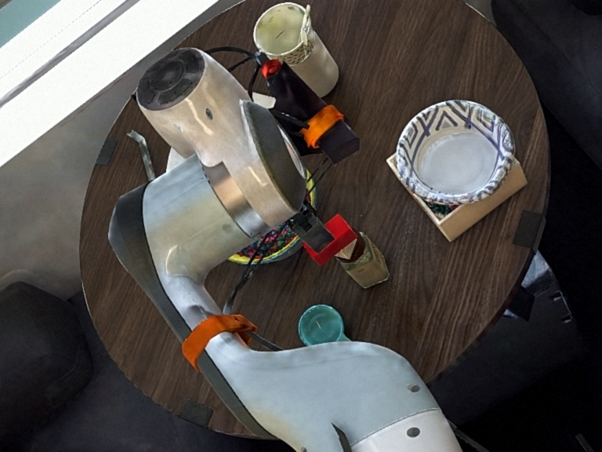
1. What's the distance from my viewpoint to the bottle near (372, 275) (centimetres)? Roughly is fine. Reply in plain English.
The camera is separated from the bottle near (372, 275) by 119 centimetres.
2. From this vantage point, how far off is the silver utensil near (143, 144) (centimetres)? Roughly is fine. Reply in plain English.
The photo places the silver utensil near (143, 144) at a depth of 148 centimetres.
3. Depth reading at the patterned bowl near (458, 146) (centimetres)? Roughly is fine. Reply in plain English.
The camera depth at the patterned bowl near (458, 146) is 118 centimetres.
4. How much distance separates the camera from pixel (362, 160) (centimetres)? Roughly is fine. Reply in plain English.
The depth of pixel (362, 160) is 130 centimetres.
5. From where this photo was taken, how far away is pixel (80, 120) (centimetres)? Roughly is fine. Reply in plain English.
The camera sees pixel (80, 120) at a depth of 190 centimetres.
6. Compare the depth of pixel (135, 239) and pixel (578, 399). Which is farther? Reply in plain English.
Between pixel (135, 239) and pixel (578, 399), the more distant from the lens is pixel (578, 399).
7. Say the depth of pixel (198, 439). (in centimetres) Roughly is fine. Reply in plain English.
Looking through the camera, pixel (198, 439) is about 203 centimetres away.
